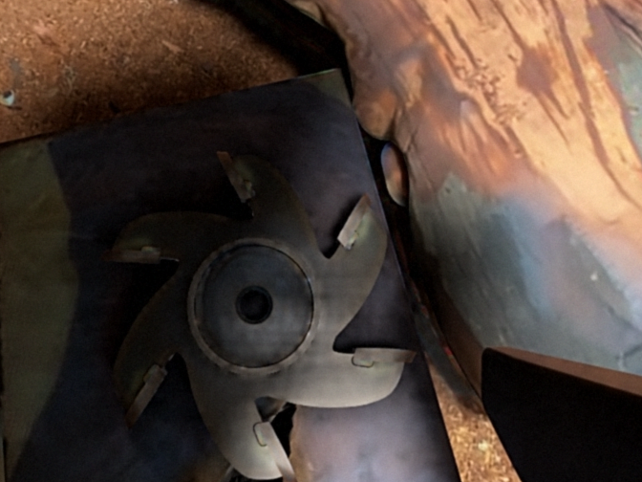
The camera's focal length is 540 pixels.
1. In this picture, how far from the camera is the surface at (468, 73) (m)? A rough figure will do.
0.23 meters
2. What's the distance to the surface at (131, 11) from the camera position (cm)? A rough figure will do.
38 centimeters
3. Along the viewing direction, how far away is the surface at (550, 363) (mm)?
86 millimeters
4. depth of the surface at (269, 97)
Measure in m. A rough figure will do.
0.15 meters
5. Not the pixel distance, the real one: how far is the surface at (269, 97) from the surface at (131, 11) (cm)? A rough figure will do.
29 centimeters
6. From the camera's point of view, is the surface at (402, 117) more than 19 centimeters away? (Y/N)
Y
